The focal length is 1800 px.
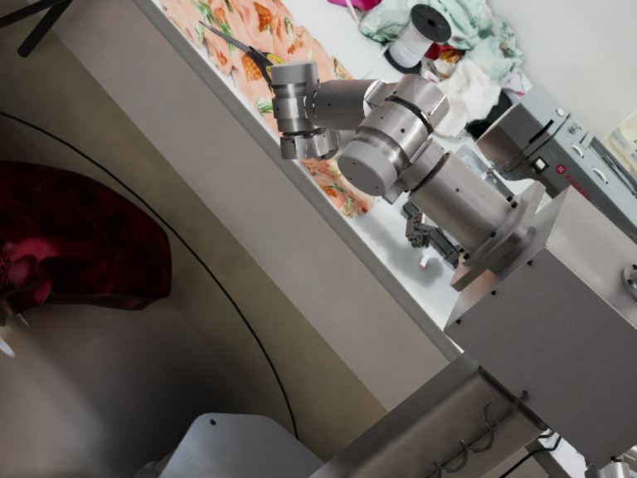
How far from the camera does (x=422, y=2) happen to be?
11.636ft

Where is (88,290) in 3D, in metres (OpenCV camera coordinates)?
(-0.463, 0.104, 3.614)

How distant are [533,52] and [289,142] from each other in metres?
1.00

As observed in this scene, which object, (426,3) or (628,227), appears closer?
(628,227)

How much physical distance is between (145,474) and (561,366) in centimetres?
99.1

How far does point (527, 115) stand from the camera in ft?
10.16

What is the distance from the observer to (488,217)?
8.299ft

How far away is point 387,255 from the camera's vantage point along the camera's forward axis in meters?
3.13

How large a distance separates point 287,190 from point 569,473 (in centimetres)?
119.9

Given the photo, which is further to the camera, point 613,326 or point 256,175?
point 256,175

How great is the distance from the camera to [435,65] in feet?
11.71

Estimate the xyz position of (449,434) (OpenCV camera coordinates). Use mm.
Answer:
(198, 295, 2708)

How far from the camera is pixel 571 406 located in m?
2.58

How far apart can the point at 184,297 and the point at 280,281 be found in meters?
0.30

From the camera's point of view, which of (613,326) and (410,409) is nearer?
(613,326)

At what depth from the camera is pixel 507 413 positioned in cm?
264.1

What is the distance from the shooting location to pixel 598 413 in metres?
2.58
